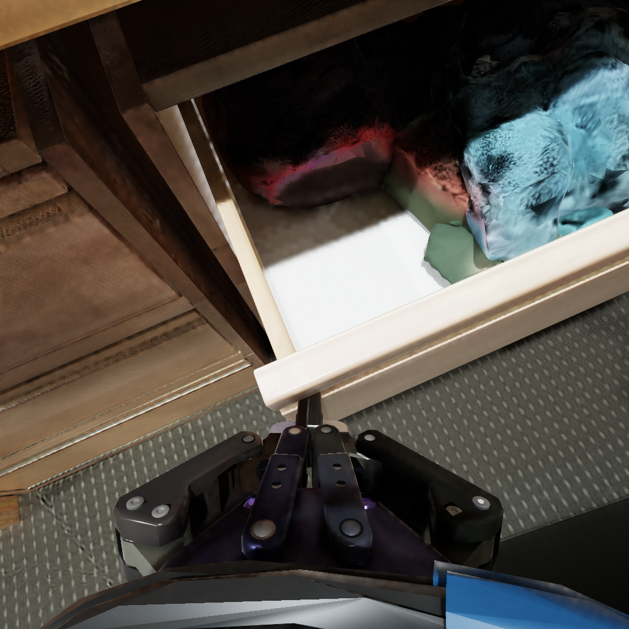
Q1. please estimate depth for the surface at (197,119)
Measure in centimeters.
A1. 29.5 cm

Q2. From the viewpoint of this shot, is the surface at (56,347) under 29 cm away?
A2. no

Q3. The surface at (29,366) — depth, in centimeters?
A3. 43.5 cm

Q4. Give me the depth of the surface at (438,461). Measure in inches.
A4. 32.5 in

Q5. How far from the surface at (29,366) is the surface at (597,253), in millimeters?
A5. 547 mm

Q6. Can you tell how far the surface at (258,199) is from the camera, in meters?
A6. 0.441 m

